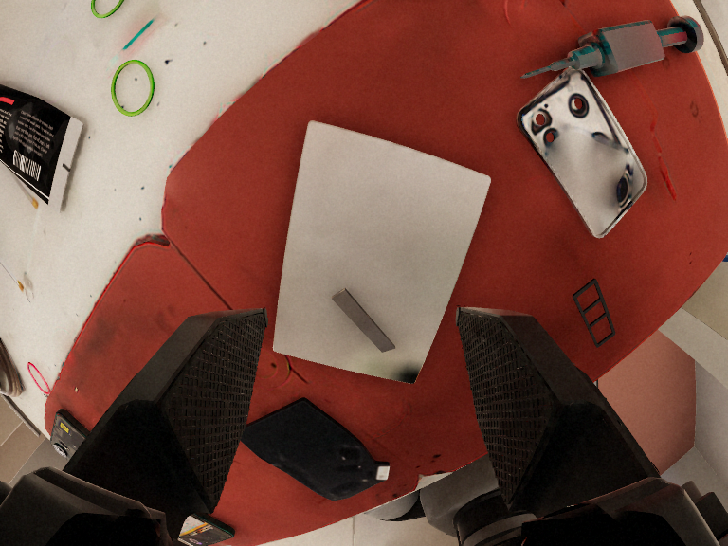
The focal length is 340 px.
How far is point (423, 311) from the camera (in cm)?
12.3
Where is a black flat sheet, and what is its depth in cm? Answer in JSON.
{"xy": [314, 432], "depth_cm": 14.9}
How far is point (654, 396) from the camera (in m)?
1.184
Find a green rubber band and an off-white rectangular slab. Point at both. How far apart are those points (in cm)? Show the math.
Green rubber band: pixel (138, 62), depth ≈ 9.4 cm
Off-white rectangular slab: pixel (408, 207), depth ≈ 11.0 cm
Difference in the image plane ≈ 12.0 cm
Depth difference = 11.0 − 9.4 = 1.6 cm
Straight-line distance = √(difference in the image plane² + depth difference²) = √(12.0² + 1.6²) = 12.1 cm
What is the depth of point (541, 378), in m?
0.043
